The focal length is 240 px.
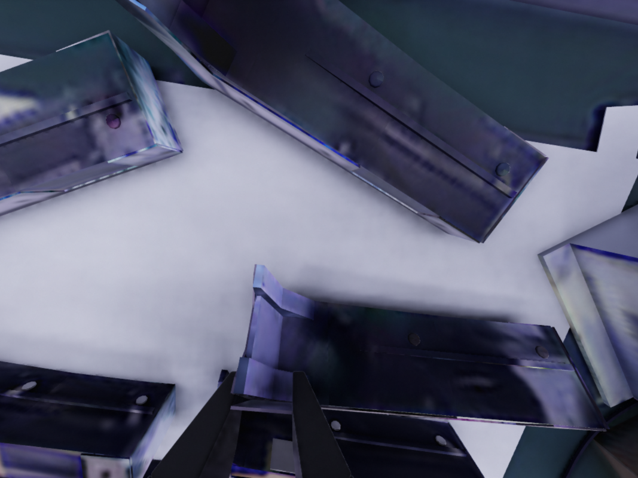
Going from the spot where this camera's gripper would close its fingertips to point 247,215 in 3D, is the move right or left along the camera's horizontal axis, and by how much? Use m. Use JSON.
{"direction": "left", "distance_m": 0.021}

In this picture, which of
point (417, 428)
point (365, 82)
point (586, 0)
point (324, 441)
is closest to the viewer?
point (324, 441)

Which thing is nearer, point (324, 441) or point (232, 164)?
point (324, 441)

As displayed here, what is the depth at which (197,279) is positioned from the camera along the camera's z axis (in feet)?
0.45

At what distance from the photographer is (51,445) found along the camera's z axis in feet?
0.34

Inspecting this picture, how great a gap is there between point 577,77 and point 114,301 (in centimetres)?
28.1

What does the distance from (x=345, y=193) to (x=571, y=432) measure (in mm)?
238

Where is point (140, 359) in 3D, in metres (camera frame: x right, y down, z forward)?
(-0.118, 0.078, 0.145)

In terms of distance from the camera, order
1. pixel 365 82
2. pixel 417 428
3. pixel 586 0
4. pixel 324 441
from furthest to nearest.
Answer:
pixel 417 428
pixel 586 0
pixel 365 82
pixel 324 441

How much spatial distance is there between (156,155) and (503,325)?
0.20 m

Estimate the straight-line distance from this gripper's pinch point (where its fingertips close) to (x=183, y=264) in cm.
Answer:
8.5

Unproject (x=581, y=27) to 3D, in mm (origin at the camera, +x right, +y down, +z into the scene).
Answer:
(125, -103, 132)

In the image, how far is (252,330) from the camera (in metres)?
0.09

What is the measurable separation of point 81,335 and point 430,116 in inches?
8.96

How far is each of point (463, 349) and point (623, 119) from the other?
14.3 cm

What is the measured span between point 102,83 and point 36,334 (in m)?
0.16

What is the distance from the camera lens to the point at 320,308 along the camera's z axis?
0.12m

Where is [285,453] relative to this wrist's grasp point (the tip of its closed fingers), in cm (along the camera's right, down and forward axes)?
(0.1, 6.2, 4.1)

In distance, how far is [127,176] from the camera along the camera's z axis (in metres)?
0.12

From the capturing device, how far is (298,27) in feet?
0.29

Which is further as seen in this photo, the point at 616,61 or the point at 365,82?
the point at 616,61

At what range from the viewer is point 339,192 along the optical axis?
5.28 inches

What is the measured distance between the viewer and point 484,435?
0.18m

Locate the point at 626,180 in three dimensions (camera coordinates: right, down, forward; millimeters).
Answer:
(161, -31, 148)

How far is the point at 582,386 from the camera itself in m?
0.13

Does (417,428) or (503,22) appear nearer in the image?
(503,22)

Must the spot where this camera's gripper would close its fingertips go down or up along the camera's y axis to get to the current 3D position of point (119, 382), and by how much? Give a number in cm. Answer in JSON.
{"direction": "down", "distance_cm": 4.1}
